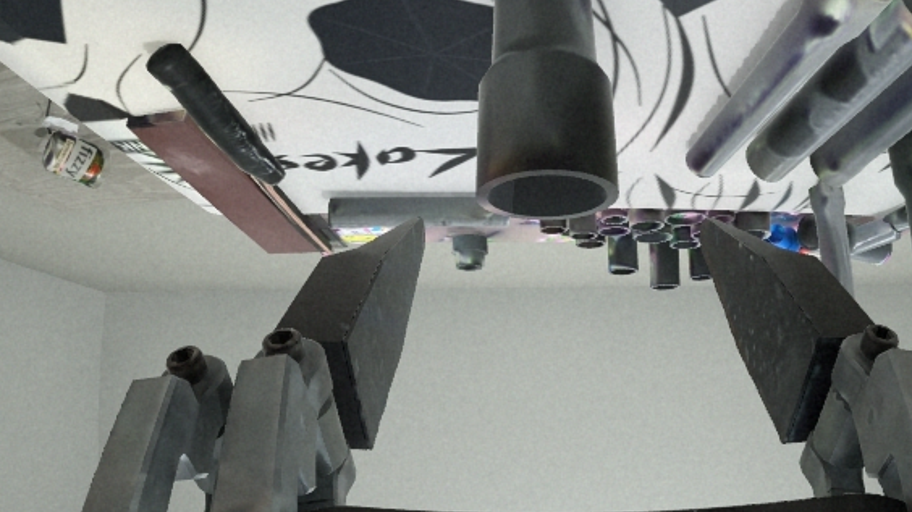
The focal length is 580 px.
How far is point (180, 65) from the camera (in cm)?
19.8
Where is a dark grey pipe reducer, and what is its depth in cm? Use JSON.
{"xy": [552, 104], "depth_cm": 15.4}
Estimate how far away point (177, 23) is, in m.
0.180
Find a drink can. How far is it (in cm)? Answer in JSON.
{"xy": [84, 170], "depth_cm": 81.9}
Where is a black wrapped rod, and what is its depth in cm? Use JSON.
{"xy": [170, 73], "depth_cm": 19.7}
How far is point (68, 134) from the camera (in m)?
0.782
